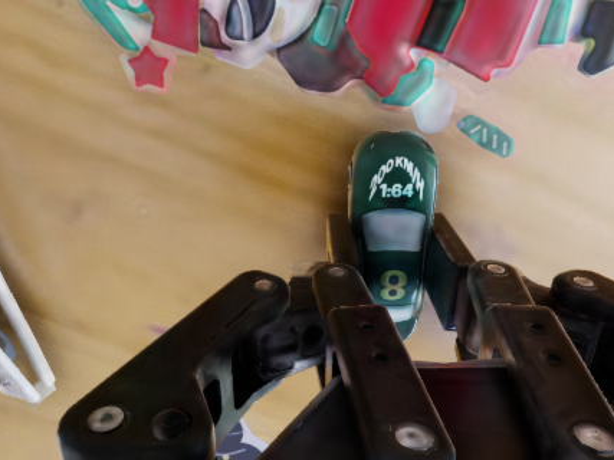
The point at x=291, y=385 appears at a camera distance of 20.3 cm.
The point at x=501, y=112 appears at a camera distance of 16.0 cm.
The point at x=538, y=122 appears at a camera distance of 16.1 cm.
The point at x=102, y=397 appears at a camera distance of 8.3 cm.
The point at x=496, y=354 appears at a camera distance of 10.1 cm.
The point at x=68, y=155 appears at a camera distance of 16.1 cm.
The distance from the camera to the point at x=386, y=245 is 15.1 cm.
